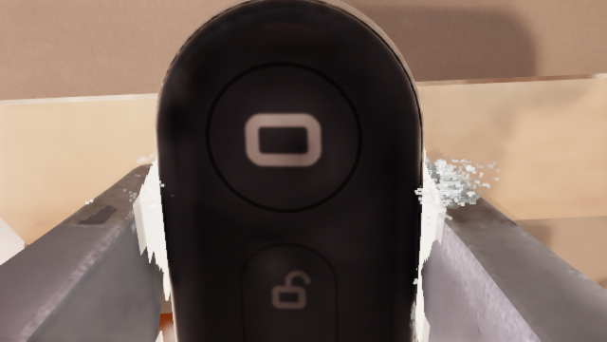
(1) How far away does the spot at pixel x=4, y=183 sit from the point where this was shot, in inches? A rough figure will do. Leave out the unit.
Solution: 7
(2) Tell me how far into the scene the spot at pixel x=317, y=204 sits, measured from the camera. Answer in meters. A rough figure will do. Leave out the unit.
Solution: 0.09
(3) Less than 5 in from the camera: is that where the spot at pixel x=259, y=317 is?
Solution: Yes
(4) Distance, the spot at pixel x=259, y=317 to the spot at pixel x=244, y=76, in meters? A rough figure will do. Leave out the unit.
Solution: 0.03
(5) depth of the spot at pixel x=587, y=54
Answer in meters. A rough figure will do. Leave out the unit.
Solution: 0.20
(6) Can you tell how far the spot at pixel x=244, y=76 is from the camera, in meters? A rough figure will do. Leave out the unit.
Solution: 0.09
